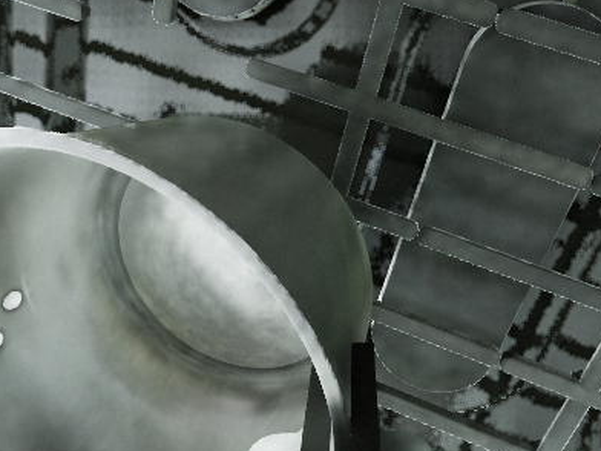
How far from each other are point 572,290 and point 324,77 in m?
0.172

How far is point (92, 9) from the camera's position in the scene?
29.9 centimetres

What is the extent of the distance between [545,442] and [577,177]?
14.6 centimetres

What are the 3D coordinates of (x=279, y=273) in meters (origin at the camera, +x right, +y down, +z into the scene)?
(-0.004, 0.010, 0.113)

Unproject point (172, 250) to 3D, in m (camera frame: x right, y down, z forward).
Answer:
(-0.054, 0.009, 0.218)

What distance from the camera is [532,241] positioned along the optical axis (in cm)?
23.0

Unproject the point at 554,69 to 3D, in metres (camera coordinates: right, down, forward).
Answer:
(0.117, -0.072, 0.193)

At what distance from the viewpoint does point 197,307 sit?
0.746 feet

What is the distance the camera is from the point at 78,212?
21.4 centimetres

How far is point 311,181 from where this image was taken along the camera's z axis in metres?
0.157

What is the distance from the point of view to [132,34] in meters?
0.296

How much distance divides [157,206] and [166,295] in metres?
0.045

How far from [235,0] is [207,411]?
19.9 centimetres

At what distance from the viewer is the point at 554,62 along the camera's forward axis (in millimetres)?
192

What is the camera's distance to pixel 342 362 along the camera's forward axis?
0.423 ft

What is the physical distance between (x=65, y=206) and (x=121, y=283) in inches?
1.94

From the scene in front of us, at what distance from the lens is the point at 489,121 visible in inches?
8.39

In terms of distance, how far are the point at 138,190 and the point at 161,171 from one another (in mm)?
103
